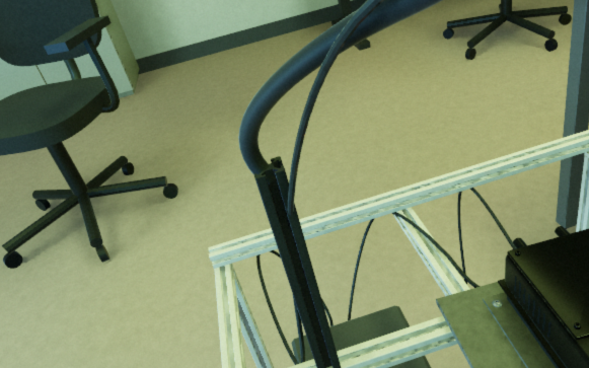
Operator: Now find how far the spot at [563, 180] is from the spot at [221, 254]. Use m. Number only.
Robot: 1.03
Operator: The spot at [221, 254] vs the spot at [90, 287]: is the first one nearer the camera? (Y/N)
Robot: Y.
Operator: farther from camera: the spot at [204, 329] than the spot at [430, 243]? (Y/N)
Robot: Y.
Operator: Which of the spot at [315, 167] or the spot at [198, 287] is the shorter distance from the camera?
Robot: spot at [198, 287]
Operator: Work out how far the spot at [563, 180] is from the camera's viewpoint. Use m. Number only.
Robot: 1.25
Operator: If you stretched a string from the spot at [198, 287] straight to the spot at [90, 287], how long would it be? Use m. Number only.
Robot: 0.38
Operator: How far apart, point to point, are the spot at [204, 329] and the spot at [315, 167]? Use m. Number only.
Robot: 0.79
